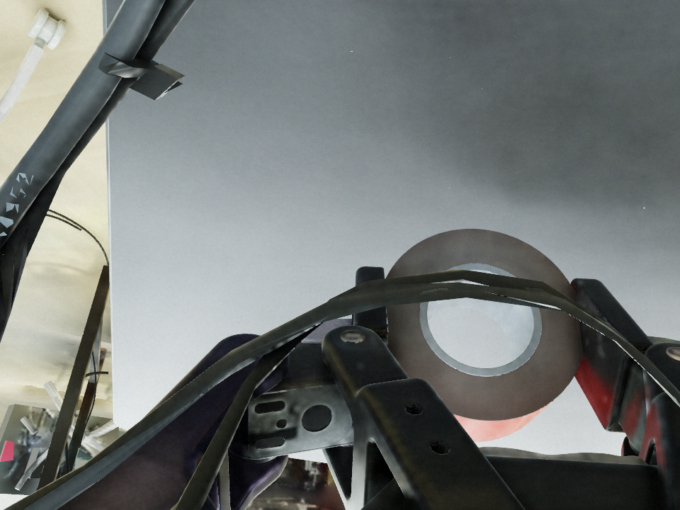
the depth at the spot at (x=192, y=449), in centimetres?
9.2 cm
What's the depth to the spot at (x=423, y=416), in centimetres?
9.3 cm
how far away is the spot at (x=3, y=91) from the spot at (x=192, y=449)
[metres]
1.445 m
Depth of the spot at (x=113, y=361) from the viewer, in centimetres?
47.9 cm
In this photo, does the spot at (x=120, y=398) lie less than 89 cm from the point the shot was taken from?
Yes
